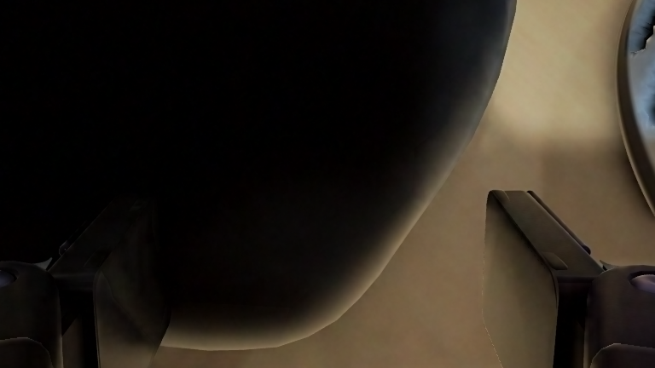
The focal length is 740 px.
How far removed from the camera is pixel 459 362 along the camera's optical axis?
206 millimetres

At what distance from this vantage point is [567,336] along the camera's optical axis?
0.256 ft

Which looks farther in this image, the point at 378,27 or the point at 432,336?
the point at 432,336

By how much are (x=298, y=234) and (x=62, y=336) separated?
50mm

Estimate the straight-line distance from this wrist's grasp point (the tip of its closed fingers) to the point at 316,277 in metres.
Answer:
0.007

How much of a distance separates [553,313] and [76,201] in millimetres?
67

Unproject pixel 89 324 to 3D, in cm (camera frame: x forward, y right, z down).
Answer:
(7.8, -2.5, 1.5)

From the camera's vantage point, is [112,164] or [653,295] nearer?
[653,295]

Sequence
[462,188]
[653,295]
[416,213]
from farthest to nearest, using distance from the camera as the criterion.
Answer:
[462,188] → [416,213] → [653,295]

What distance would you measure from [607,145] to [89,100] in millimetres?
186

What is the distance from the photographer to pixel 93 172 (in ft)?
0.349

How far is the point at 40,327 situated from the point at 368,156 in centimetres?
7.3

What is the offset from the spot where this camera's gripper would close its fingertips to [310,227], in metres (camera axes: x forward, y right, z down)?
(0.000, -0.002, -0.003)

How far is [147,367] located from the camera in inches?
3.99

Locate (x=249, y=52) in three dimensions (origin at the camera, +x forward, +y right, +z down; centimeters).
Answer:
(11.1, -1.2, -2.0)

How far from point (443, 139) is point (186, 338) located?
0.196 ft

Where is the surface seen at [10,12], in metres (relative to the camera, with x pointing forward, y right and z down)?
(0.106, -0.045, -0.025)

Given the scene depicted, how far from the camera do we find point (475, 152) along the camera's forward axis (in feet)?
0.776

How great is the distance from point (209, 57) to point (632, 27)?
0.619ft

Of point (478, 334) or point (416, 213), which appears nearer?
point (416, 213)

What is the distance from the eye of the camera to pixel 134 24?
106mm

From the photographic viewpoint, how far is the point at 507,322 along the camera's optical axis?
0.099 metres

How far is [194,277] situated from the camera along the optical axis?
113 mm

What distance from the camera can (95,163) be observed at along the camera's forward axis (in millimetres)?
106

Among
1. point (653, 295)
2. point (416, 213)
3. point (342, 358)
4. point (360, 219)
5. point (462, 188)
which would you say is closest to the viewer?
point (653, 295)

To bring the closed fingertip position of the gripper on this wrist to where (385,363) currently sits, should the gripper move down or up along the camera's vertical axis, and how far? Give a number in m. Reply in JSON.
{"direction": "down", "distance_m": 0.039}

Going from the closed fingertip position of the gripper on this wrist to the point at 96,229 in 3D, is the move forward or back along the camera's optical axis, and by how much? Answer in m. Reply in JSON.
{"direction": "back", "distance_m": 0.026}
